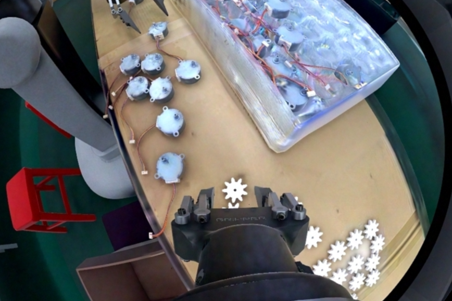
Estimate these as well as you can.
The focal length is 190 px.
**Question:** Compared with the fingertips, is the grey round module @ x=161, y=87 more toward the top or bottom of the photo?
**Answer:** The grey round module @ x=161, y=87 is closer to the top edge than the fingertips.

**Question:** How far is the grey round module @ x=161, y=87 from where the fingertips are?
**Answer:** Around 179mm, I'd say.

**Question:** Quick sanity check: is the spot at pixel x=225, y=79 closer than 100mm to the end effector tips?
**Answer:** no

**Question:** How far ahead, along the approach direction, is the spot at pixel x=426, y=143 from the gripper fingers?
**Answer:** 30mm forward.

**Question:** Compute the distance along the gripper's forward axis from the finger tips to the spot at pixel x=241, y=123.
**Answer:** Looks like 45mm.

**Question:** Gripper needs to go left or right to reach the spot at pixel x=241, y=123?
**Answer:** It's right for the spot at pixel x=241, y=123.

